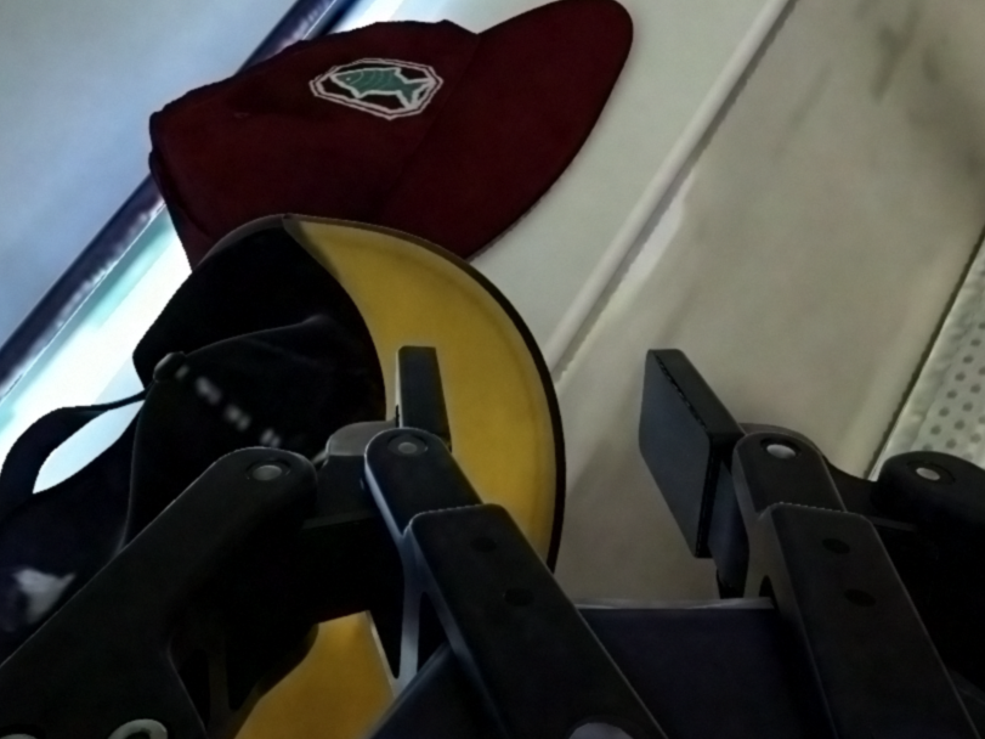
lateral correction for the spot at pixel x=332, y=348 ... left
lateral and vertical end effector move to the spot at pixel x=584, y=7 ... right: 6.2 centimeters, then up: 6.8 centimeters
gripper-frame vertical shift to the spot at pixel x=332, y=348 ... down: 5.3 centimeters
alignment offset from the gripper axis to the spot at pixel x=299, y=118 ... left: 6.4 centimeters, then up: 2.3 centimeters
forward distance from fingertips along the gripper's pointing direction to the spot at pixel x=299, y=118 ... 22.5 centimeters
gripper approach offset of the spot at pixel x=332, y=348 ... 15.0 centimeters
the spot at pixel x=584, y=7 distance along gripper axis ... 24.6 centimeters
